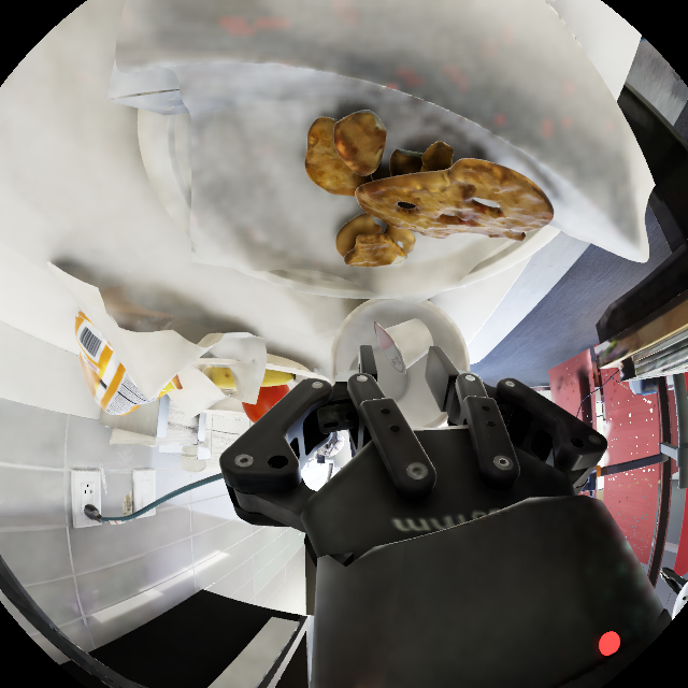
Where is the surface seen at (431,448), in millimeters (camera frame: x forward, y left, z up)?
(86, -27, -33)

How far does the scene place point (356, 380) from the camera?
0.122m

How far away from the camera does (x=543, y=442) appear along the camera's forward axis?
0.106 metres

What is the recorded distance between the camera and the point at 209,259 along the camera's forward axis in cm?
11.6

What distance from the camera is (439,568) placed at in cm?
3.2

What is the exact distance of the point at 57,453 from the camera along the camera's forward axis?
1.002ft

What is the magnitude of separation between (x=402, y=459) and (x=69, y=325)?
366mm

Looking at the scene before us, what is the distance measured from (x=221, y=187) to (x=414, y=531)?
120 millimetres

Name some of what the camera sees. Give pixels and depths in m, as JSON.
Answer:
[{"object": "crumpled white napkin", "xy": [152, 363], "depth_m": 0.169}, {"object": "golden-brown snack", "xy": [504, 220], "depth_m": 0.072}, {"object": "white plate", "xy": [158, 138], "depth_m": 0.057}]

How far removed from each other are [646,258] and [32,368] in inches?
23.54

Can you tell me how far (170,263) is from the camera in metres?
0.144

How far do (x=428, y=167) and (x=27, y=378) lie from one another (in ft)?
1.773

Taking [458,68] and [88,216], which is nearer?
[458,68]

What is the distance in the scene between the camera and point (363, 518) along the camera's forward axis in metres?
0.062

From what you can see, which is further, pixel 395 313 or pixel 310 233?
pixel 395 313

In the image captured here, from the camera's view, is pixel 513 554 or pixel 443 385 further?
pixel 443 385

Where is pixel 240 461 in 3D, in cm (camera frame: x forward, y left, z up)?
(7.6, 2.9, -3.3)

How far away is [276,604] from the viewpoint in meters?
1.059
